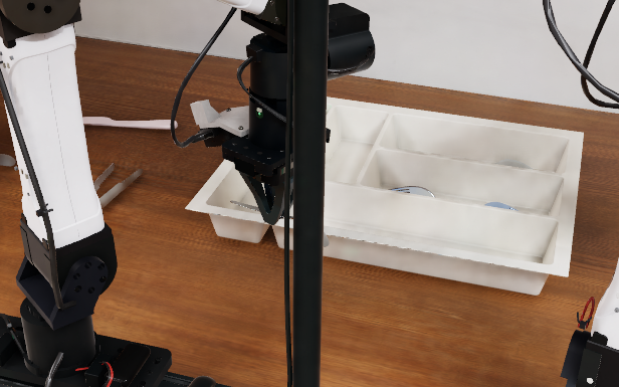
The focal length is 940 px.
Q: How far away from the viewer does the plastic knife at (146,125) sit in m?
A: 1.36 m
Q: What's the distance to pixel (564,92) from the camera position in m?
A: 1.43 m
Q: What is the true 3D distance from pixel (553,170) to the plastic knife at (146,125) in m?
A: 0.57 m
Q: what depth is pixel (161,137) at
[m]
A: 1.35 m
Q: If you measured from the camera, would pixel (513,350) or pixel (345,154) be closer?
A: pixel (513,350)
